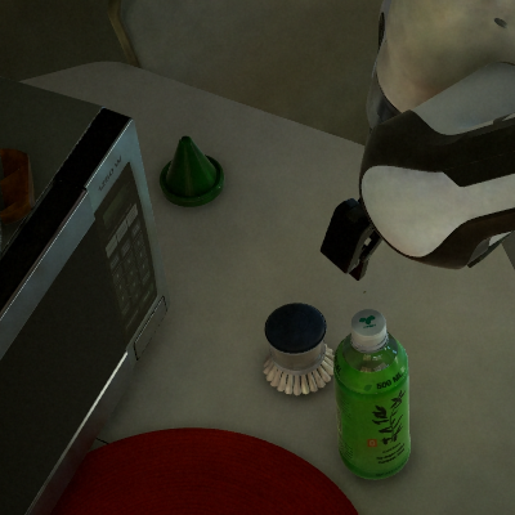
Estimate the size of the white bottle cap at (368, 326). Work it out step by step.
Actual size ≈ 3.2 cm
Edge pixels: (368, 309), (368, 346)
Apparent size = 346 - 309 = 37 px
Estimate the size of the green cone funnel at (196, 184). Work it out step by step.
Actual size ≈ 6.1 cm
Edge pixels: (170, 161), (213, 199)
Apparent size = √((213 - 170)² + (199 - 161)²) = 57 px
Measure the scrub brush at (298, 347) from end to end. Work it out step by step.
Actual size ≈ 9.1 cm
Edge pixels: (297, 395), (300, 302)
Apparent size = √((300 - 297)² + (395 - 302)²) = 93 px
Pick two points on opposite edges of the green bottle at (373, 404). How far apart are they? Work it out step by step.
Actual size ≈ 6.4 cm
Edge pixels: (336, 406), (408, 404)
Apparent size = √((408 - 336)² + (406 - 404)²) = 72 px
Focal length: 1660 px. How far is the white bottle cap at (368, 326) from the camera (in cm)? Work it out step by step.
Depth = focal length × actual size / apparent size = 1660 × 3.2 / 37 = 143.6 cm
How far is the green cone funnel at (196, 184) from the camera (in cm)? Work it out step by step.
Depth = focal length × actual size / apparent size = 1660 × 6.1 / 57 = 177.6 cm
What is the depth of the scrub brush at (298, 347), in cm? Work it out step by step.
Depth = focal length × actual size / apparent size = 1660 × 9.1 / 93 = 162.4 cm
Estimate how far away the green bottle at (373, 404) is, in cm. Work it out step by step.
Depth = focal length × actual size / apparent size = 1660 × 6.4 / 72 = 147.6 cm
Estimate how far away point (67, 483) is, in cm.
152.0
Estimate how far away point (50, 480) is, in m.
1.484
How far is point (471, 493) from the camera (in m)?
1.527
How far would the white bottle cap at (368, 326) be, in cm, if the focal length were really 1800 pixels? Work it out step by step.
Depth = focal length × actual size / apparent size = 1800 × 3.2 / 37 = 155.7 cm
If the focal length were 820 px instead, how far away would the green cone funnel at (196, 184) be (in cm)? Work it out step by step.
Depth = focal length × actual size / apparent size = 820 × 6.1 / 57 = 87.8 cm
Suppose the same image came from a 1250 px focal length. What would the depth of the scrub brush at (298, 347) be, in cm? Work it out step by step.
Depth = focal length × actual size / apparent size = 1250 × 9.1 / 93 = 122.3 cm
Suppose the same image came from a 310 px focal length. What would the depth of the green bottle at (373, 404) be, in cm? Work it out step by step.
Depth = focal length × actual size / apparent size = 310 × 6.4 / 72 = 27.6 cm
